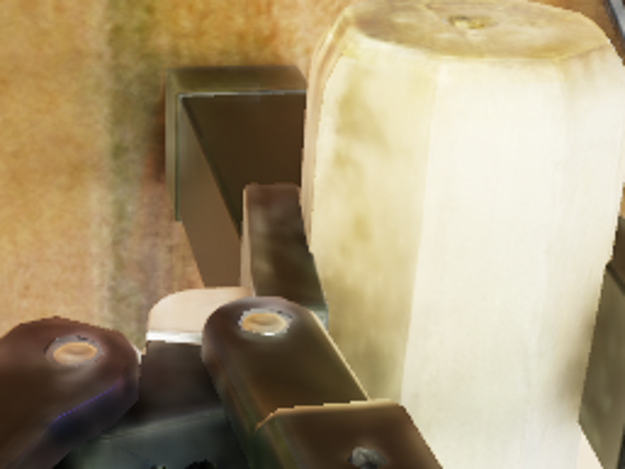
Pick the nearer of pixel (604, 86) and pixel (285, 173).
pixel (604, 86)

Could you estimate how far pixel (509, 166) is from the camera?
roughly 5.4 inches

What distance separates pixel (526, 42) from the camera?
roughly 5.5 inches

Camera-to-pixel (567, 229) range?
roughly 5.6 inches

What distance separates pixel (334, 251) from the camera?
roughly 5.8 inches

Say the depth of pixel (502, 256).
roughly 5.5 inches

How far are pixel (334, 251) and pixel (604, 86) from each other?
roughly 1.4 inches

